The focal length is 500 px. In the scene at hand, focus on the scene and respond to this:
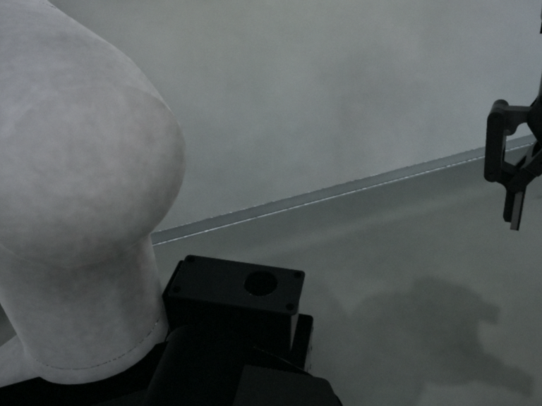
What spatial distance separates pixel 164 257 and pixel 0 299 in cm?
32.7

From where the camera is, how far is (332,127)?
1.945 feet

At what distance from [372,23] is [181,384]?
1.323ft

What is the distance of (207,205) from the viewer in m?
0.59

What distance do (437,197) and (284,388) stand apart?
1.579ft

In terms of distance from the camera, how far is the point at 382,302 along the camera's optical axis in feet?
1.98

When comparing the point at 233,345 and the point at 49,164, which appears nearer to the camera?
the point at 49,164

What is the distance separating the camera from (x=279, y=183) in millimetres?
614

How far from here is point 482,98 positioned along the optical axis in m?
0.66

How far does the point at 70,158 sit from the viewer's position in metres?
0.20

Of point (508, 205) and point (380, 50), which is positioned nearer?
point (508, 205)

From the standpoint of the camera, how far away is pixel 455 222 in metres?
0.72

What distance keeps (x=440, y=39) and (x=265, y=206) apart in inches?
11.32

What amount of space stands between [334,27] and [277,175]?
0.18 metres

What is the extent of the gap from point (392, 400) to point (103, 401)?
28.4 cm

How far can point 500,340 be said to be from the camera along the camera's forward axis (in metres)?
0.56

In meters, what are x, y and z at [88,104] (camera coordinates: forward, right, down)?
(0.206, -0.073, -0.039)

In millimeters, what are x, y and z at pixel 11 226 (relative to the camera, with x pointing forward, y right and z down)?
(210, -105, 10)

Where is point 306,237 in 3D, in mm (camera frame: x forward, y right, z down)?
(698, 50, 48)

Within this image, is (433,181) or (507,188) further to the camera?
(433,181)

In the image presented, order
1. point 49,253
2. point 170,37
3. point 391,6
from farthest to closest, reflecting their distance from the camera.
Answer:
point 391,6
point 170,37
point 49,253

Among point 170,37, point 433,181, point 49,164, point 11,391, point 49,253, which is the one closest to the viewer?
point 49,164

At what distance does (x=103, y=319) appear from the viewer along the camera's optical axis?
1.157 feet
